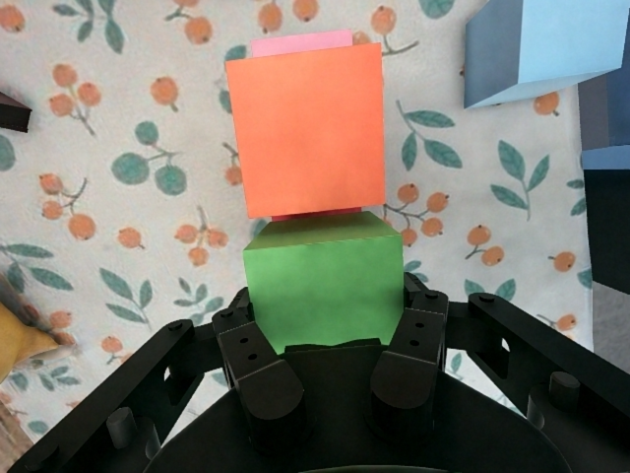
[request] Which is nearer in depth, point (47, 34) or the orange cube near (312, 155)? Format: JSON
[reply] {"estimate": "orange cube near (312, 155)"}
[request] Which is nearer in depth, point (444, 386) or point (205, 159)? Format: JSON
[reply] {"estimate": "point (444, 386)"}
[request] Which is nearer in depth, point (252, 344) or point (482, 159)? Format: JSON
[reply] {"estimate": "point (252, 344)"}
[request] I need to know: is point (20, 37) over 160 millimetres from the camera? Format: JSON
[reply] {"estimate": true}
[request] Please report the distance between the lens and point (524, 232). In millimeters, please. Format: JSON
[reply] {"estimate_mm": 277}
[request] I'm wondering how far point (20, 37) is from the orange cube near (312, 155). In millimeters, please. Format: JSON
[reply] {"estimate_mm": 317}
